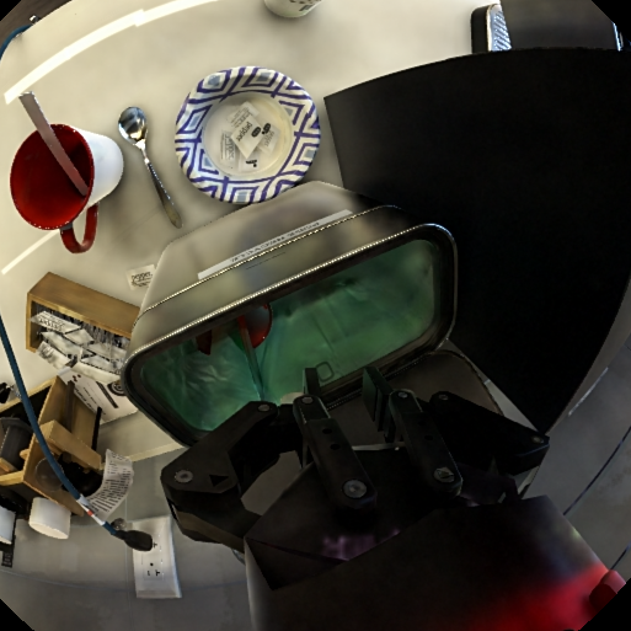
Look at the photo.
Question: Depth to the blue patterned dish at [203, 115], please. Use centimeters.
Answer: about 23.8 cm

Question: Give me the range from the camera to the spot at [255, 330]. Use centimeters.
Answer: about 30.1 cm

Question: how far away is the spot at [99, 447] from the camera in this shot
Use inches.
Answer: about 14.6 in

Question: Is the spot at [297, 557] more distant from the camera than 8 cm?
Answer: no

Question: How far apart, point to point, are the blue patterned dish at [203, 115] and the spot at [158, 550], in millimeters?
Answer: about 504 mm

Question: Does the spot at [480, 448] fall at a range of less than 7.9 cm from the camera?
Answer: no

